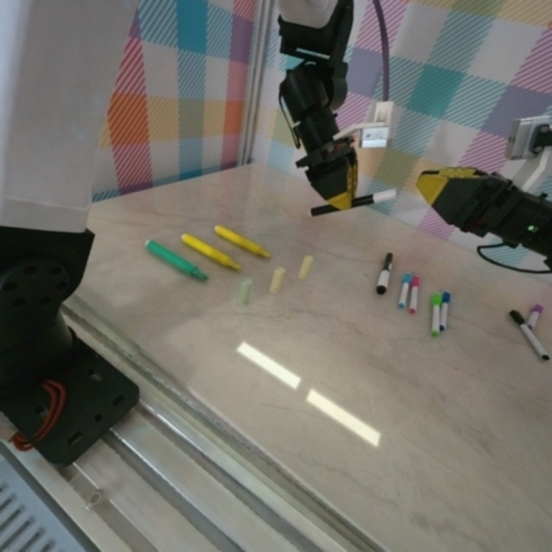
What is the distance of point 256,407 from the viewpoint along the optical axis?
0.261 metres

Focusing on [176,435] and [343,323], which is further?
[343,323]

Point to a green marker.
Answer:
(154,249)

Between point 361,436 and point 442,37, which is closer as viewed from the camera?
point 361,436

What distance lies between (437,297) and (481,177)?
0.237 metres

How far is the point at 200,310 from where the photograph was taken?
1.113 ft

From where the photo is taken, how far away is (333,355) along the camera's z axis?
0.330 meters

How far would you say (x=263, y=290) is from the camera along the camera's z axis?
39.4 cm

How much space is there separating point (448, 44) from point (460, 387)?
69.1cm

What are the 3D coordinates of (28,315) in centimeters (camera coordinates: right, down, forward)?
(-16.4, 2.6, 16.9)

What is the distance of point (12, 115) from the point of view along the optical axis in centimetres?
12.9

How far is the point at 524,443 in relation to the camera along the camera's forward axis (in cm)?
29.5

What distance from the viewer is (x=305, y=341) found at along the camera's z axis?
338mm

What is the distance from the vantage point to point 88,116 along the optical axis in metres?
0.154

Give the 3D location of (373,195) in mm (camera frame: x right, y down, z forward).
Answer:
(148, -123, 386)

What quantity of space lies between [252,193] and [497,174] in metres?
0.490

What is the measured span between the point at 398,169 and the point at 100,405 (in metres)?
0.795

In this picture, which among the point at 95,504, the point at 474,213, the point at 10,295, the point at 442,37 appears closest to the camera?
the point at 10,295

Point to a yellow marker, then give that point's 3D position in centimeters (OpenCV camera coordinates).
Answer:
(257, 249), at (-3.3, -4.7, 45.4)
